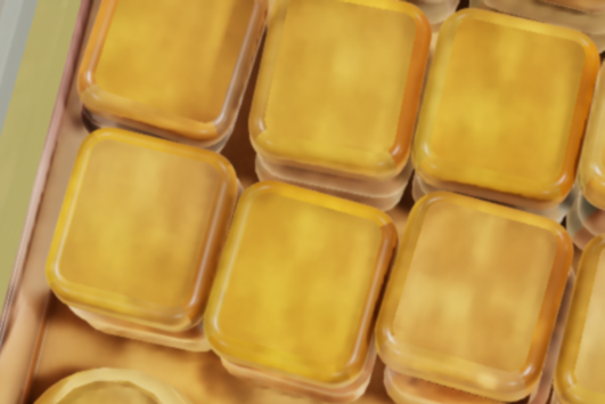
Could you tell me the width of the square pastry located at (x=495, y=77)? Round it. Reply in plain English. Roughly 2 inches.
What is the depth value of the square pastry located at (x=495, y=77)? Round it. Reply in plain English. I'd estimate 22 inches.
